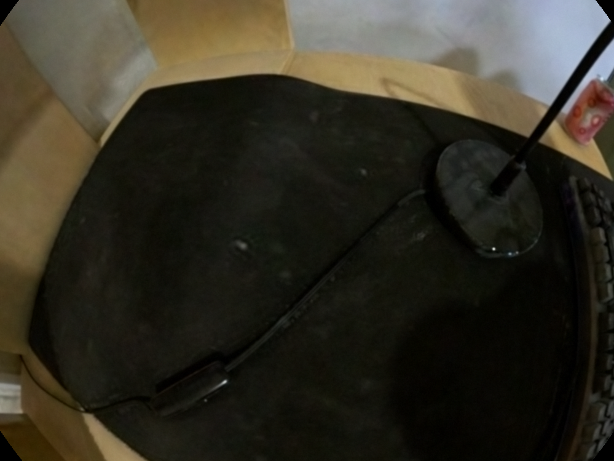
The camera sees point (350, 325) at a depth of 163 mm.
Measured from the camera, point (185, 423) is 125 mm away.
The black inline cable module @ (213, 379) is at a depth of 131 mm.
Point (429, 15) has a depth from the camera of 421 mm.
